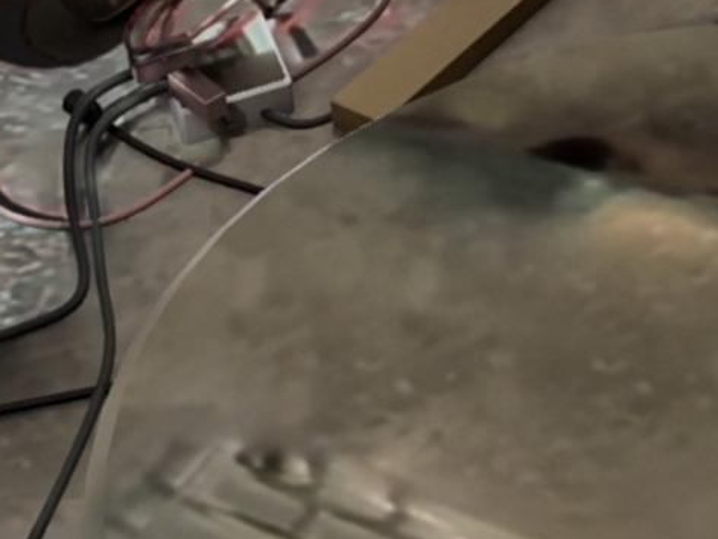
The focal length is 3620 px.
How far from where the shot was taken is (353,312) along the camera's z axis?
49.37 inches

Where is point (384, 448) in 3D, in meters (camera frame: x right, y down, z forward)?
(0.008, 0.059, 1.204)

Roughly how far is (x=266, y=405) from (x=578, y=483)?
0.367 feet

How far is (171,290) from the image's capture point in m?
1.274

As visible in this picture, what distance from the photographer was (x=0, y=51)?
8.463ft

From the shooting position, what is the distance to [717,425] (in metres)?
1.202

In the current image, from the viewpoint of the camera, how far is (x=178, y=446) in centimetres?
121.0

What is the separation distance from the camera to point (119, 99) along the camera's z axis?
2526mm

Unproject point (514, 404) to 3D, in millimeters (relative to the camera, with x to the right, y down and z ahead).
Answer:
(52, 45, 1216)

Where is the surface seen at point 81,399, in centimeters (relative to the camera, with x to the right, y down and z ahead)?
(-17.7, 8.3, 229.8)

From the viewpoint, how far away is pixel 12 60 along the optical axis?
8.433ft

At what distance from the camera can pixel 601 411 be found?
121.0 cm

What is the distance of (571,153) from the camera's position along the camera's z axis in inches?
51.56
